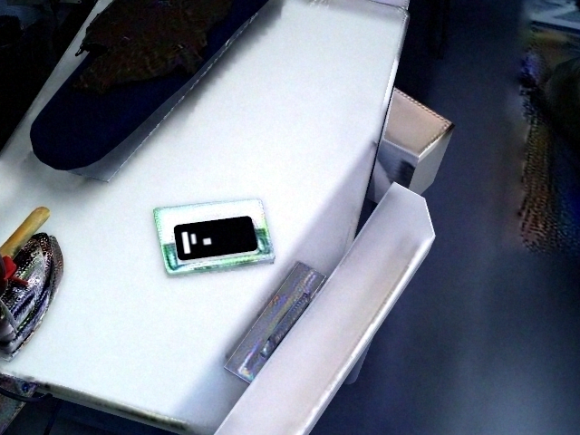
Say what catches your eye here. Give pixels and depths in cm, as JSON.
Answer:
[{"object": "dark blue ironing board", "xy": [130, 116], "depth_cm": 133.9}, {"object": "flat box", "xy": [232, 207], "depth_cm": 139.9}, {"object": "dark brown cloth", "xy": [132, 48], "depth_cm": 140.4}]

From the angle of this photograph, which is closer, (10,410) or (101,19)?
(10,410)

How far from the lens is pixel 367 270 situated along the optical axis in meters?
1.277

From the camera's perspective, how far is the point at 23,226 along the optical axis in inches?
47.29

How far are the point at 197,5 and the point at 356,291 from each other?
2.332 ft

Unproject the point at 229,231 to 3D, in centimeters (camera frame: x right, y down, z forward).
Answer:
(-11.7, 2.7, 135.6)

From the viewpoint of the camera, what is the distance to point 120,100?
1.356m

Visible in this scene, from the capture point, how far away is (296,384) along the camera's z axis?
114.2 cm

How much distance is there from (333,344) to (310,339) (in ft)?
0.135

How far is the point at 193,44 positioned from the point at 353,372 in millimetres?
1006

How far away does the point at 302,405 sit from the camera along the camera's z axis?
112.3 cm

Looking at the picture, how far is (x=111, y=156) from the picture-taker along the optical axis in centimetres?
145.9

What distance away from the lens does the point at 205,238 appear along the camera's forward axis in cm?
134.3

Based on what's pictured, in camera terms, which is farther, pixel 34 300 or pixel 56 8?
pixel 56 8

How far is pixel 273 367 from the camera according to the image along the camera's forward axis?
45.51 inches

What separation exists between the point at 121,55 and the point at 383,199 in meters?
0.595

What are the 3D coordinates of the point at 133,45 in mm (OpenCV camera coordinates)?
(-316, -347, 1408)

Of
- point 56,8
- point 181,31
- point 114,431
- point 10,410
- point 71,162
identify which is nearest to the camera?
point 10,410
